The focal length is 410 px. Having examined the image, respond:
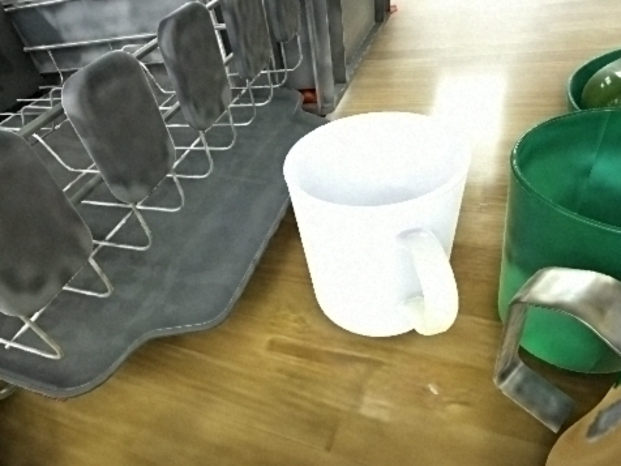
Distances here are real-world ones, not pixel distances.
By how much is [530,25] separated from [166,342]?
1.635 feet

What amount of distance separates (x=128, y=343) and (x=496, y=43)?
0.459 meters

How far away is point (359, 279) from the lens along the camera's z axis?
167 mm

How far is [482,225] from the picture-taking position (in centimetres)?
25.0

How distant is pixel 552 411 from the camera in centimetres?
13.4

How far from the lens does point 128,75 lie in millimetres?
156

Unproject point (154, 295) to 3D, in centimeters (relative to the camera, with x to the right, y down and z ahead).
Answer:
(-8.2, 3.3, 20.7)

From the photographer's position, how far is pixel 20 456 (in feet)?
0.566

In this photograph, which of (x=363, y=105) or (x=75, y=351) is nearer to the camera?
(x=75, y=351)

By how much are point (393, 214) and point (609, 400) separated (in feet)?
0.251

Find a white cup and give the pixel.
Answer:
[406,214]

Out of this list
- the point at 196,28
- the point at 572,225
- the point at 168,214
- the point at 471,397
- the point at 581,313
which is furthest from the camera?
the point at 168,214

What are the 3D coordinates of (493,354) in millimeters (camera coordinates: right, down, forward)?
(81, 55, 185)

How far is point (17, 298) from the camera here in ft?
0.391

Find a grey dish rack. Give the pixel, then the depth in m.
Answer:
[16,196], 0.117 m

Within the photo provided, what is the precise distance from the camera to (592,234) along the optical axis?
0.125m

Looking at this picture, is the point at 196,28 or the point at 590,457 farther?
the point at 196,28

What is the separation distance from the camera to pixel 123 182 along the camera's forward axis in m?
0.158

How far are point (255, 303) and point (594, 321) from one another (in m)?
0.160
